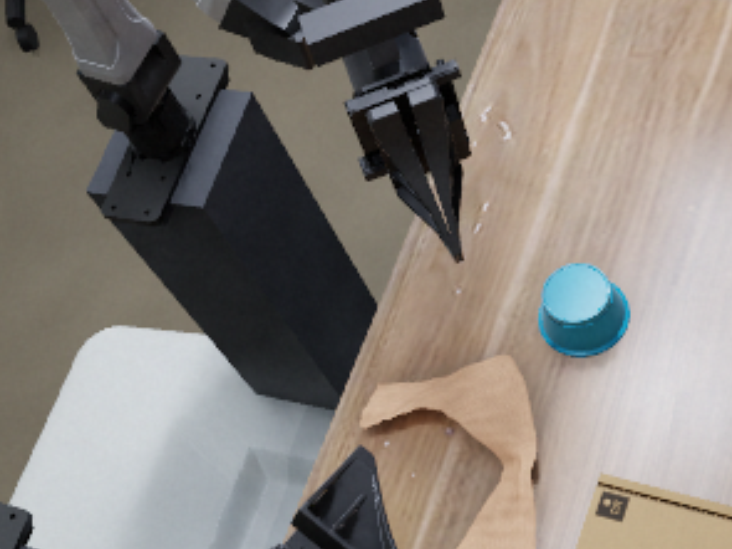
Determine the distance from the blue cup located at <579, 309> to pixel <110, 291>. Use a full sentence.
Answer: In the real scene, the blue cup located at <579, 309> and pixel <110, 291> are separated by 146 centimetres, point to point.
Give me the direct distance from pixel <348, 284> to pixel <495, 38>. Use a full sentence.
Answer: The distance from pixel <348, 284> to pixel <495, 38> is 44 centimetres.
how far between pixel <1, 306> and pixel <60, 209>
Use a full sentence.
Answer: From pixel <1, 306> to pixel <60, 209> it is 22 centimetres.
Can you tell if the blue cup located at <579, 309> is more than 300 centimetres away from the camera? (yes/no)
Answer: no
What is the distance between the camera and pixel <127, 421>? Use a full sentence.
Answer: The range from the camera to pixel <127, 421> is 179 centimetres.
Camera distance of pixel <1, 306>? Use a full sentence.
Answer: Pixel <1, 306> lies at roughly 245 centimetres from the camera.
